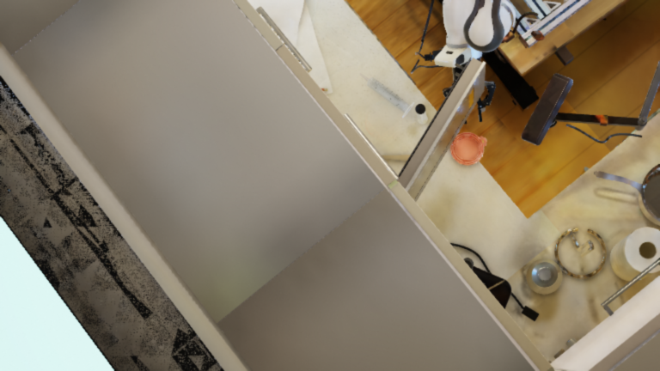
Q1. Give the depth of pixel (594, 282) relative to the camera. (in feet) A rough figure will do. Say it as you would aloud.
A1. Eleven feet

Q2. How far does the camera sit from the open metal ring seen at (571, 232) in feet? A rough figure will do. Say it as you would aloud.
A2. Eleven feet

Q3. the depth at the metallic flared container seen at (544, 271) in feet? A rough figure will do. Say it as you would aloud.
A3. Ten feet

Q4. Which of pixel (455, 279) and pixel (621, 162) is the camera farther from?
A4. Pixel (621, 162)

